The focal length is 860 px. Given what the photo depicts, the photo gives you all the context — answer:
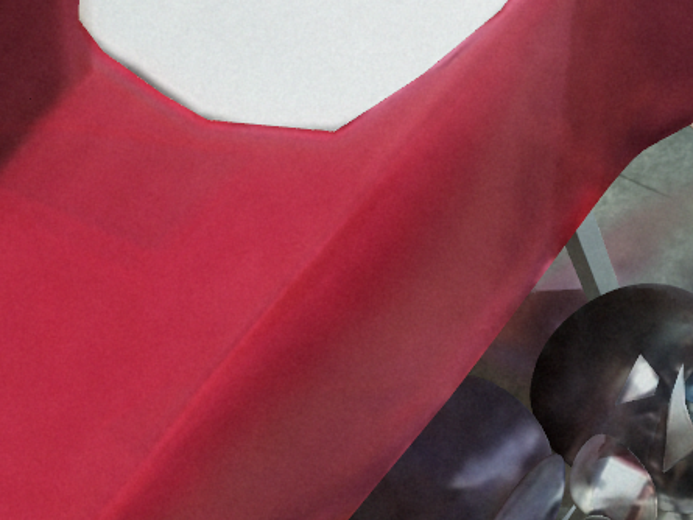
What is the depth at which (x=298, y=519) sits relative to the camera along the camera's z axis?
1.135 feet

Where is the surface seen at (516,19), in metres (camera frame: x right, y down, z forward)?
(0.061, -0.087, 0.314)

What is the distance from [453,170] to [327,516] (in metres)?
0.153

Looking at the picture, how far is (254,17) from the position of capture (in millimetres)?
372

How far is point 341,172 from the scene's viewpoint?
310 millimetres

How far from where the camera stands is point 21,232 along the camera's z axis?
36.5 centimetres

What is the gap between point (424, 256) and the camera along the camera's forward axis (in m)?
0.340

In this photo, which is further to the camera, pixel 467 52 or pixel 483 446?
pixel 483 446

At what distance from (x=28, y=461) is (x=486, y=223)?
0.194 m

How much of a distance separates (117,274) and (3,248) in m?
0.066

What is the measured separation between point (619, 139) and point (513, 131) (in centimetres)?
6.4

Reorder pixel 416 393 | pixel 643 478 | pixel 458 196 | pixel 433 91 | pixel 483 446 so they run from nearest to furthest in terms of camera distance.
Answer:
pixel 433 91 → pixel 458 196 → pixel 416 393 → pixel 483 446 → pixel 643 478

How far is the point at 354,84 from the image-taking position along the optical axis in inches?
12.94

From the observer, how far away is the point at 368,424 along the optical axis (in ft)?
1.165

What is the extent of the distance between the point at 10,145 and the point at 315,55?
0.496ft

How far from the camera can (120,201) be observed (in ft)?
1.147

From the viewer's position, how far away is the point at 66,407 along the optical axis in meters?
0.308

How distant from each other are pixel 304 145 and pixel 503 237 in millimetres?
95

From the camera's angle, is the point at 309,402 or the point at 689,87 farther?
the point at 689,87

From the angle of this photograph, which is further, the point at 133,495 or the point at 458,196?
the point at 458,196

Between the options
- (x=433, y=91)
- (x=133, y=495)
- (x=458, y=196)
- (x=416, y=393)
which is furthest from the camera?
(x=416, y=393)

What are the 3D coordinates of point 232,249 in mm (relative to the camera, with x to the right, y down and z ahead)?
(-41, -4, 313)

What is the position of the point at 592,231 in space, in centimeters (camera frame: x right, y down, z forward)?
(31.7, -3.7, 110.3)
